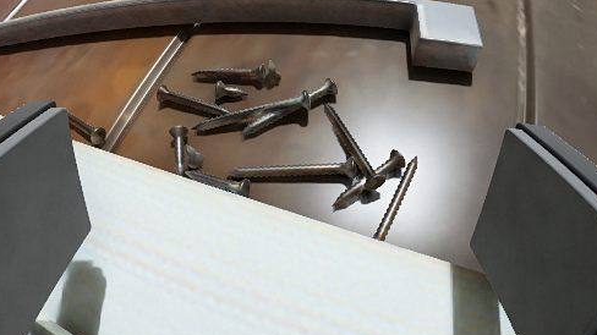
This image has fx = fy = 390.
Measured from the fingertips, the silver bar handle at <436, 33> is 8.3 cm away.
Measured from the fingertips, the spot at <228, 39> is 9.1 cm away.
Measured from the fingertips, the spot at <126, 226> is 4.7 cm away.
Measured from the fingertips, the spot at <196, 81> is 7.8 cm away.
